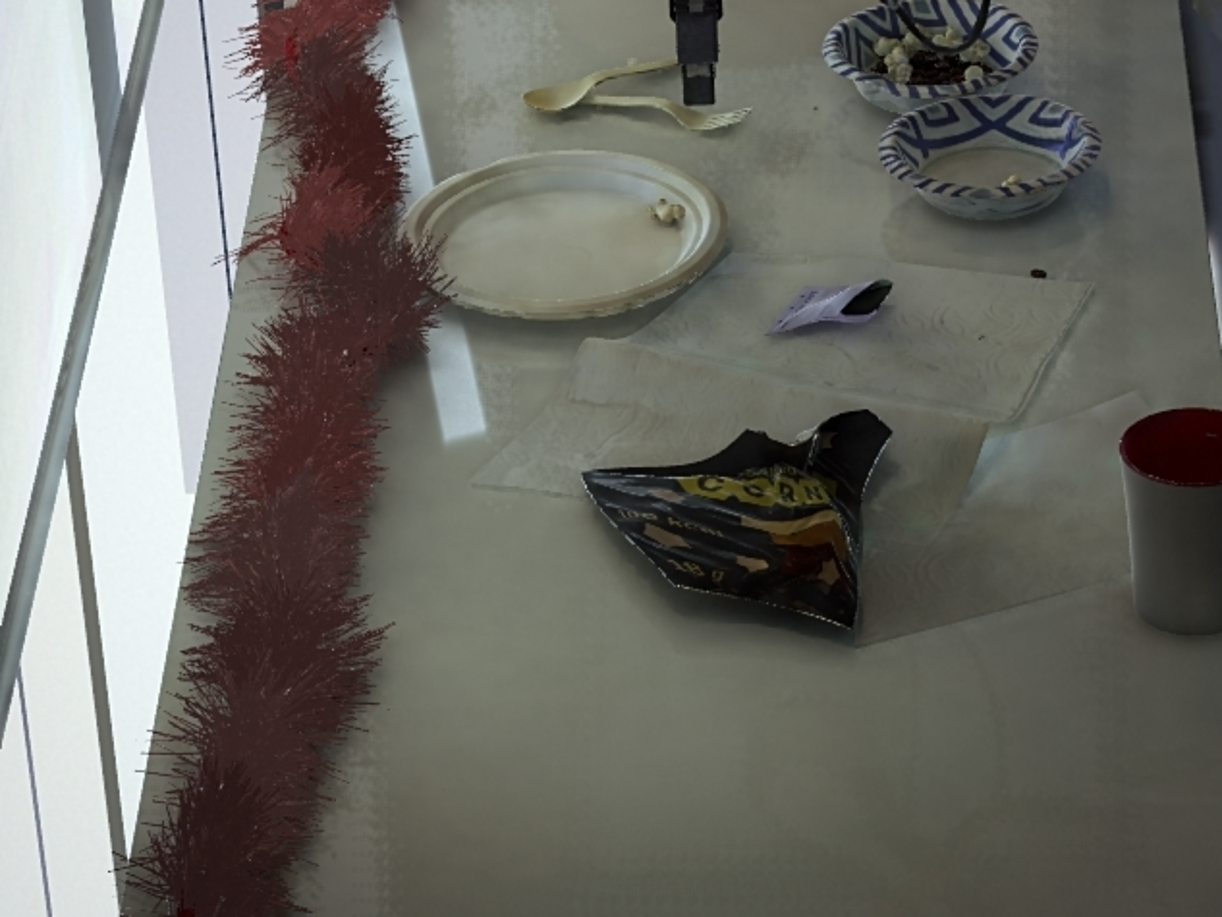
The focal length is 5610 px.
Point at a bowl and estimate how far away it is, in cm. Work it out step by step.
Position in the image: (983, 141)
Edge pixels: (880, 157), (1096, 157)
Size in pixels = 1096 - 880 = 216 px
True size: about 14.5 cm
Depth = focal length * true size / size in pixels = 5610 * 14.5 / 216 = 376.6 cm
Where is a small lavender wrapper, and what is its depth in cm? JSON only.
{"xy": [813, 300], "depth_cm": 367.2}
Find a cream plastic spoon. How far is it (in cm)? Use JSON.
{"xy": [555, 93], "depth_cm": 395.1}
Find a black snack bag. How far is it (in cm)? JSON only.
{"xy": [773, 537], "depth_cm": 337.1}
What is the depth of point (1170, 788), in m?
3.20
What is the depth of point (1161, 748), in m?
3.23
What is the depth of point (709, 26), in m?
3.65
